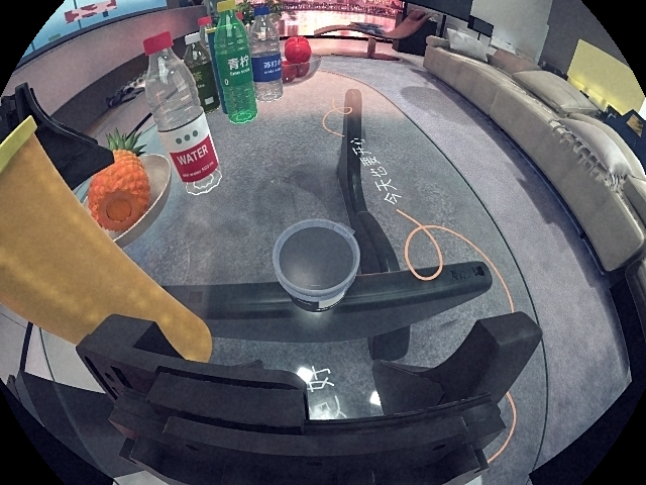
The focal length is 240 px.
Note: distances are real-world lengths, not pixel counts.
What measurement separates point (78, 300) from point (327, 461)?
111mm

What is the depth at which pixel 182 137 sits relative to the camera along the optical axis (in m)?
0.229

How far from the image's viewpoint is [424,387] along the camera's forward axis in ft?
0.243

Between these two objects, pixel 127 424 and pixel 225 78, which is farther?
pixel 225 78

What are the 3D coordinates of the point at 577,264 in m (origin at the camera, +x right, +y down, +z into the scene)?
(1.170, 0.100, 0.675)

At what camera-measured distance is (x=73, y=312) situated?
61mm

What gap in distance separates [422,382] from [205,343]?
0.588 ft

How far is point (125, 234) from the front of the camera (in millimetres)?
225

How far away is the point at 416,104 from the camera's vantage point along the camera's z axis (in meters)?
1.384

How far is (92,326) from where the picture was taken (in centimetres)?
7.3

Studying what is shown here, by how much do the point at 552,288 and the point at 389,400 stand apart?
979 mm

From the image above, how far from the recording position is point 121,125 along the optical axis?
42.70 inches

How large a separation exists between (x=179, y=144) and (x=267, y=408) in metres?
0.292

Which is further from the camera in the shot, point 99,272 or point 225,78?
point 225,78

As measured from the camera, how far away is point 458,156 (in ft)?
3.400

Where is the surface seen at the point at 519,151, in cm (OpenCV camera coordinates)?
(130.3, -60.6, 116.9)

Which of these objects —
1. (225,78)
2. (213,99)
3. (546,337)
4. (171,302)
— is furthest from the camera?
(546,337)

